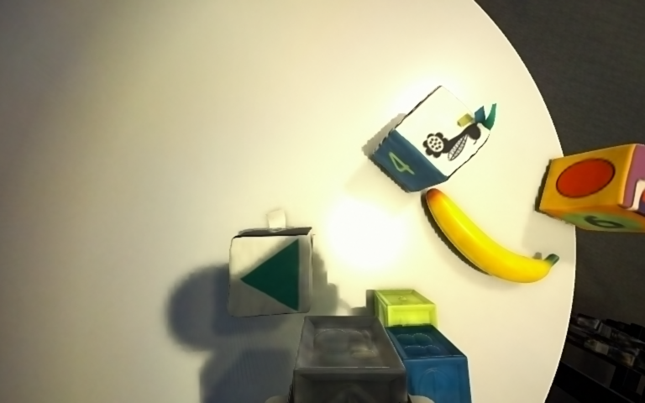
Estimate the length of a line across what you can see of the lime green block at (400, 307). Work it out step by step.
True span: about 7.5 cm
Endpoints: (374, 307), (436, 309)
Apparent span = sqrt((436 - 374)^2 + (309 - 307)^2) = 62 px
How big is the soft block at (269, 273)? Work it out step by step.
True span: about 11.8 cm
Endpoints: (268, 314), (273, 211)
Apparent span = sqrt((273 - 268)^2 + (314 - 211)^2) = 103 px
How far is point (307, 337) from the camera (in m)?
0.13
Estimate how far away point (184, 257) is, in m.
0.28
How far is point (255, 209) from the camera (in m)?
0.28
